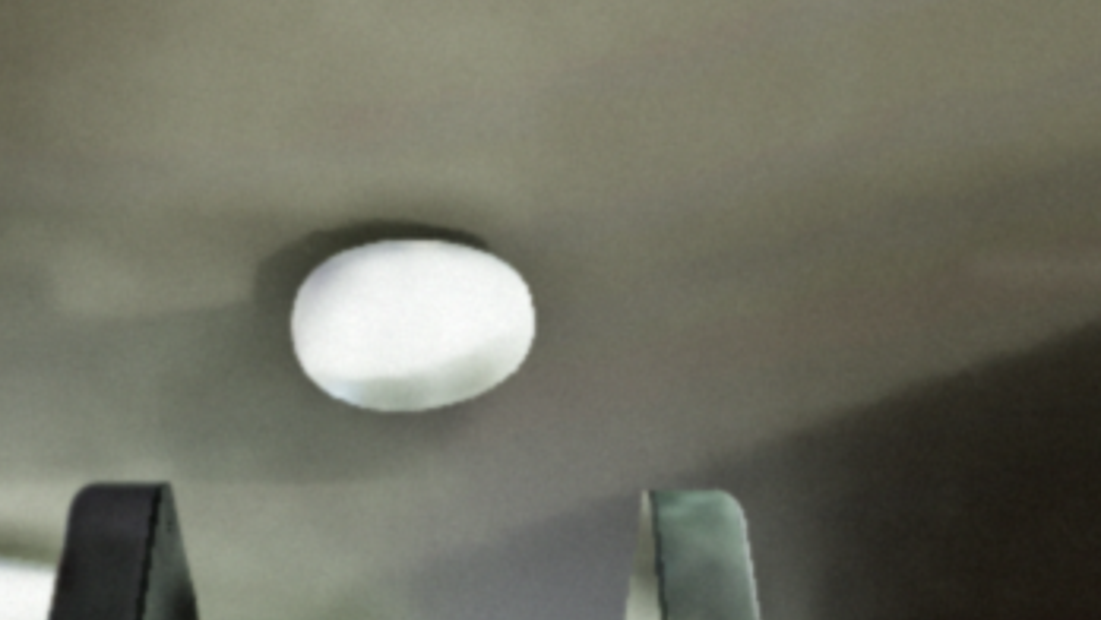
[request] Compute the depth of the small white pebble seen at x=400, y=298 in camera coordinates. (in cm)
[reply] 13.5
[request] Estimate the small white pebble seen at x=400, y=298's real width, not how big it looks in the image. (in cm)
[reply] 2.1
